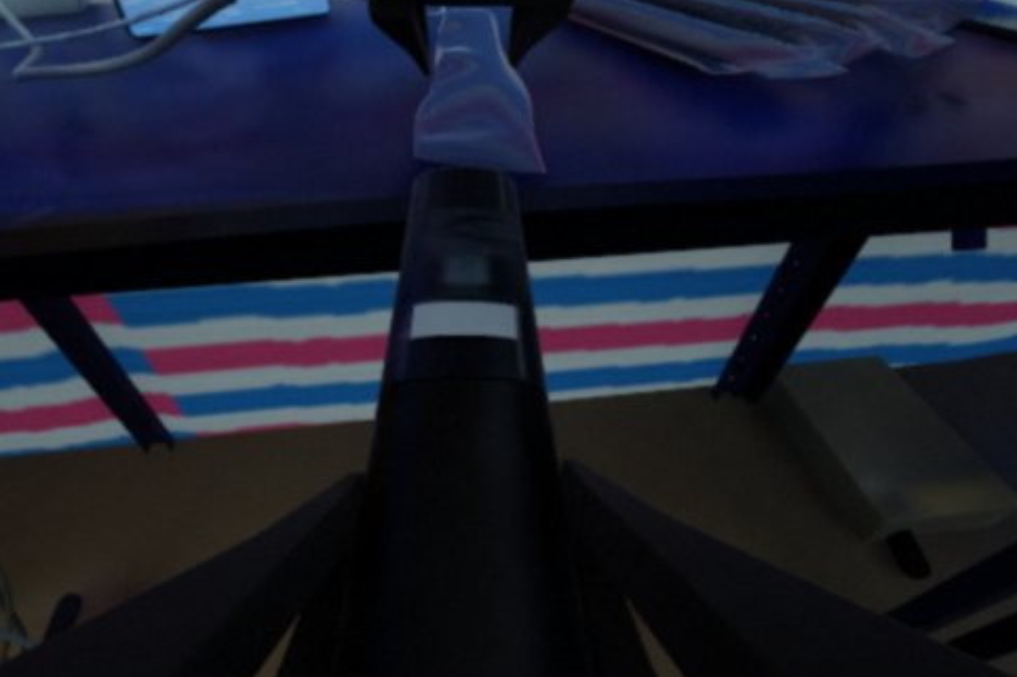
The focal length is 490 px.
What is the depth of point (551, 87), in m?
0.306
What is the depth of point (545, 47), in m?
0.370
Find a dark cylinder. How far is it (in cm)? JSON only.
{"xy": [456, 292], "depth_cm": 13.2}
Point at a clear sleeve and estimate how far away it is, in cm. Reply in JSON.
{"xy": [769, 53], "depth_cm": 29.1}
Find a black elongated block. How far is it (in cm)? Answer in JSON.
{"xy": [467, 475], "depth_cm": 9.1}
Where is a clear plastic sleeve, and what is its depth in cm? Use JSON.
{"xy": [463, 91], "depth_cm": 23.9}
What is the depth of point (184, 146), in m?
0.245
